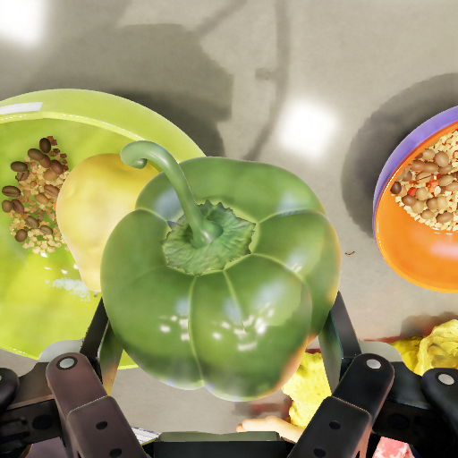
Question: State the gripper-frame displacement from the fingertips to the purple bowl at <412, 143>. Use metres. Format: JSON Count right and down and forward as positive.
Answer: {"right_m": 0.109, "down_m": -0.028, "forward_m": 0.116}

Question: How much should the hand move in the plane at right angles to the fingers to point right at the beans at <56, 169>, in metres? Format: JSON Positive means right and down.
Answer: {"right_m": -0.113, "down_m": 0.000}

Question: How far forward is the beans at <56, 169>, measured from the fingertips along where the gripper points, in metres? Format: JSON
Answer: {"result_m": 0.152}

